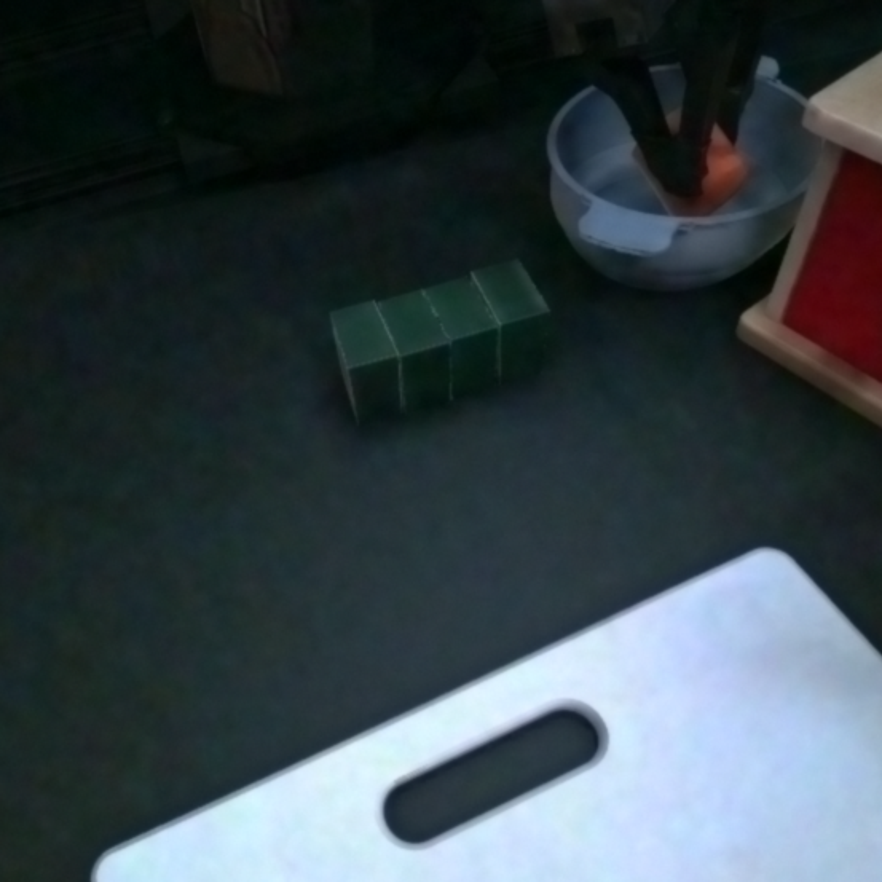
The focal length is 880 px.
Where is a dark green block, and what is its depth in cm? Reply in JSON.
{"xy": [364, 330], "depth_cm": 38.1}
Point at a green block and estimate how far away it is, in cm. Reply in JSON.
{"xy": [413, 337], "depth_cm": 37.5}
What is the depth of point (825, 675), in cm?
30.1
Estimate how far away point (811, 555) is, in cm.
33.4
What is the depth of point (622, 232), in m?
0.372
